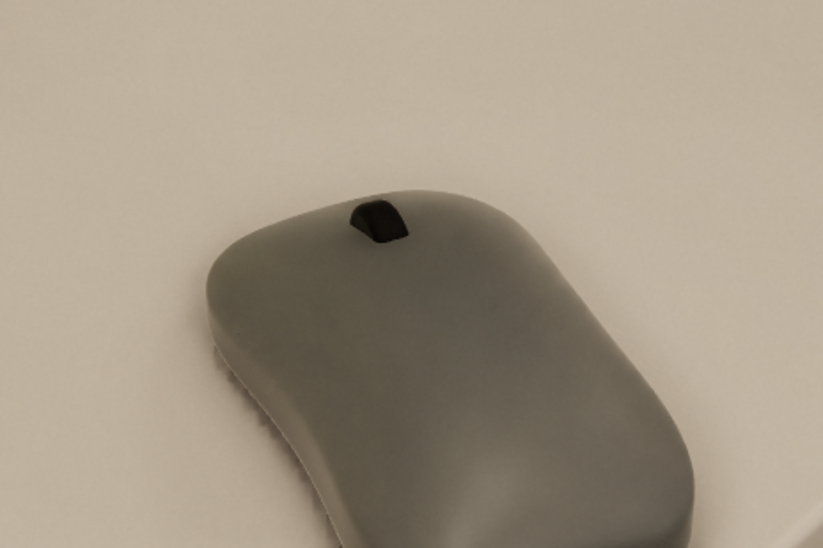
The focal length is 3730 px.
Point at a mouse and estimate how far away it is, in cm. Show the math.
Position in the image: (398, 414)
Edges: (314, 487), (590, 312)
Span in pixels = √((590 - 314)² + (487 - 312)²) = 327 px
Real span ≈ 6.0 cm
Depth = focal length × real span / span in pixels = 3730 × 6.0 / 327 = 68.4 cm
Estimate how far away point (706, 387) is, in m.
0.721
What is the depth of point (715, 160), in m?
0.774
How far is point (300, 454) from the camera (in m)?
0.690
